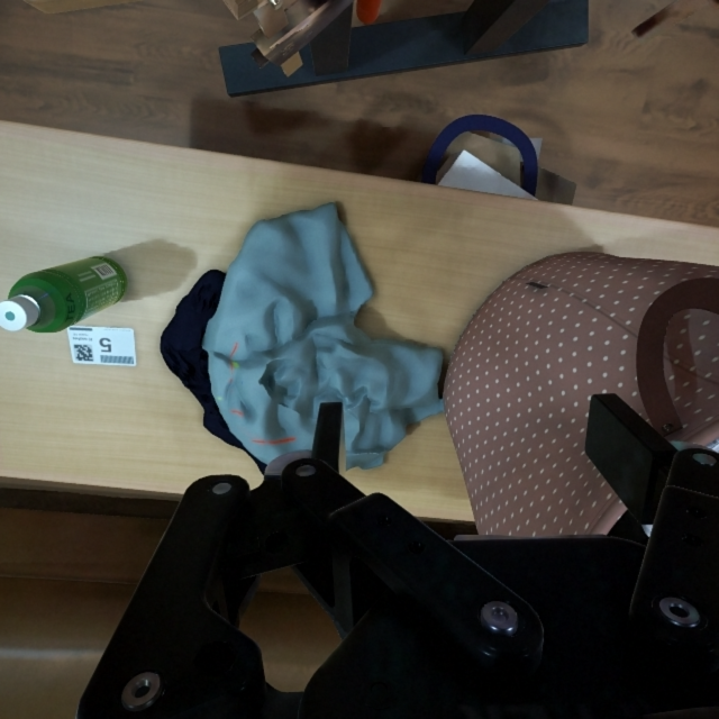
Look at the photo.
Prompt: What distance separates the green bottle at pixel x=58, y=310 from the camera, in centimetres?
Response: 52.3

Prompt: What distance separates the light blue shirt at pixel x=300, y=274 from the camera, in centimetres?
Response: 65.2

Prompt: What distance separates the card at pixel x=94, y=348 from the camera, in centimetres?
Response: 70.6

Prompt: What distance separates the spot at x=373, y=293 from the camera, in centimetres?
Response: 69.2

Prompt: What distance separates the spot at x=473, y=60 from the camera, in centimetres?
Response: 94.8

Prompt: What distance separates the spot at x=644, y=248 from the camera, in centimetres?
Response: 69.8

